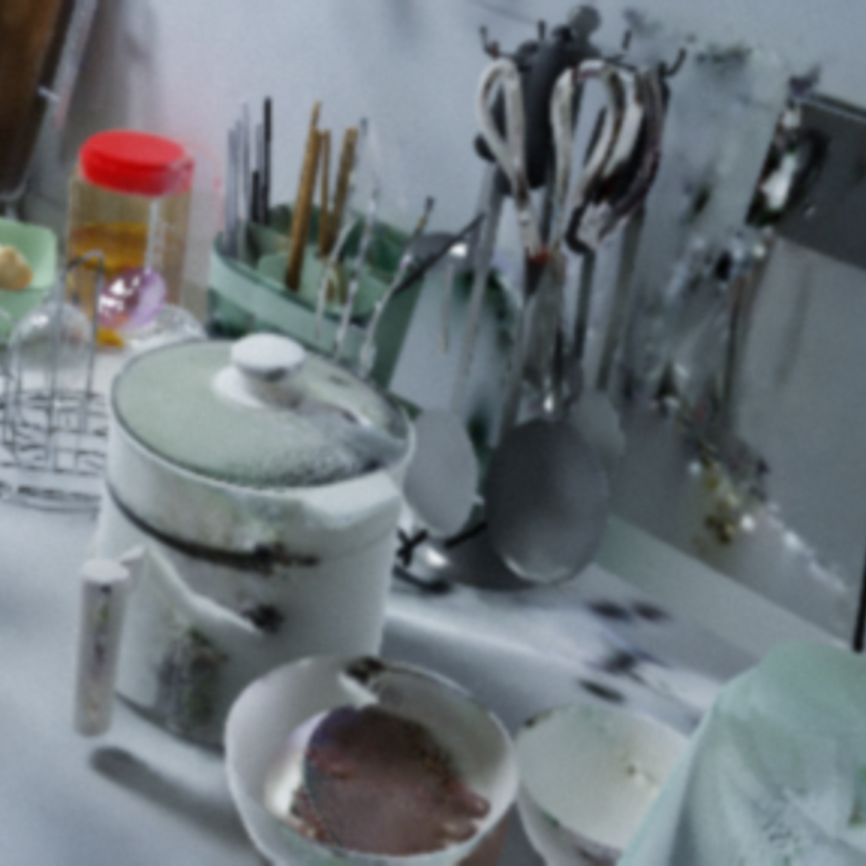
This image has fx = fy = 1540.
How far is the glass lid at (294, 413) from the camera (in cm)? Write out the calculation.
True span ≈ 16.2 cm
Edges: (114, 413), (405, 413)
Span in the image = 405 - 114 = 291 px
Depth = focal length * true span / span in the image = 1540 * 16.2 / 291 = 85.7 cm
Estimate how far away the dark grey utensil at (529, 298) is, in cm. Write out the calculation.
True span ≈ 36.5 cm
Edges: (499, 591), (559, 24)
Span in the image = sqrt((559 - 499)^2 + (591 - 24)^2) = 570 px
Depth = focal length * true span / span in the image = 1540 * 36.5 / 570 = 98.6 cm
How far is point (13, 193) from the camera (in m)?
1.263
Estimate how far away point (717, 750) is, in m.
0.561
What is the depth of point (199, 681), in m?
0.818
